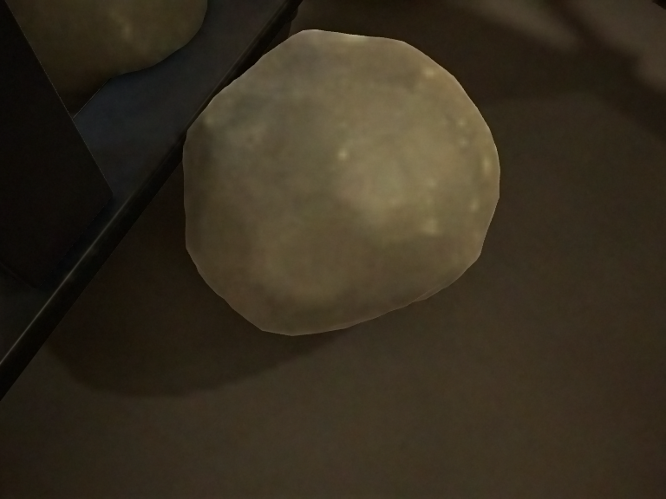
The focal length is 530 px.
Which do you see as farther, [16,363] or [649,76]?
[649,76]

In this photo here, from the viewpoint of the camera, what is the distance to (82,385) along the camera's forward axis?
16.16 inches

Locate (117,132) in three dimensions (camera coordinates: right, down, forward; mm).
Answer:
(-155, -84, 380)

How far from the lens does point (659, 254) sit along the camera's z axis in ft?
1.67

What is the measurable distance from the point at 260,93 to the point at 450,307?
0.26m

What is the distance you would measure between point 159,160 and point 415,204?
0.19m

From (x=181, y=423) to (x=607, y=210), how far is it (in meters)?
0.44

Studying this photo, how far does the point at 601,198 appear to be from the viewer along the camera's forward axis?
1.731 ft

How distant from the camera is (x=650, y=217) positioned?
1.720 ft

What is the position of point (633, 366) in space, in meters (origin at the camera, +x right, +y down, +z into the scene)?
(0.260, 0.101, 0.459)

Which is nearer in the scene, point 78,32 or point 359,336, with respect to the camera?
point 78,32

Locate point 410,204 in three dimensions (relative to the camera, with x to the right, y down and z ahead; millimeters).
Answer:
(42, -25, 289)

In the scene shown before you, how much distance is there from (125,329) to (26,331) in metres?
0.12

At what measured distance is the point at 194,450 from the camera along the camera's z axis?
399 mm

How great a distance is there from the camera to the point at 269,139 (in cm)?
29.2

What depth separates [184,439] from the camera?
40.1cm

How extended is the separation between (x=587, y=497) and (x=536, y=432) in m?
0.06

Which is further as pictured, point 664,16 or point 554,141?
point 664,16

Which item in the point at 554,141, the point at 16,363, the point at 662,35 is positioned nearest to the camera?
the point at 16,363

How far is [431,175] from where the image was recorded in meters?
0.29

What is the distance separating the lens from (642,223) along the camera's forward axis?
0.52 metres

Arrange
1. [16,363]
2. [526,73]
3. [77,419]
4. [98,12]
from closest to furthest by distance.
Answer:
[16,363] < [98,12] < [77,419] < [526,73]

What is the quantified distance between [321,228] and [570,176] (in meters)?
0.36
